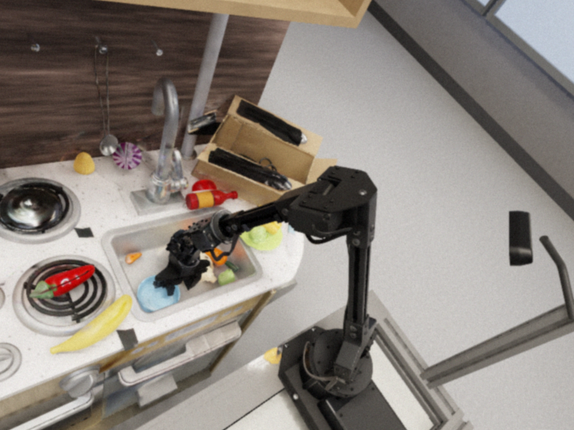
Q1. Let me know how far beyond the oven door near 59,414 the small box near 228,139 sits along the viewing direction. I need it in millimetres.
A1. 282mm

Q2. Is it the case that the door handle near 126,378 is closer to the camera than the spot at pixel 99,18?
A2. No

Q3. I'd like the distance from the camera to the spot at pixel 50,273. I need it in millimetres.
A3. 589mm

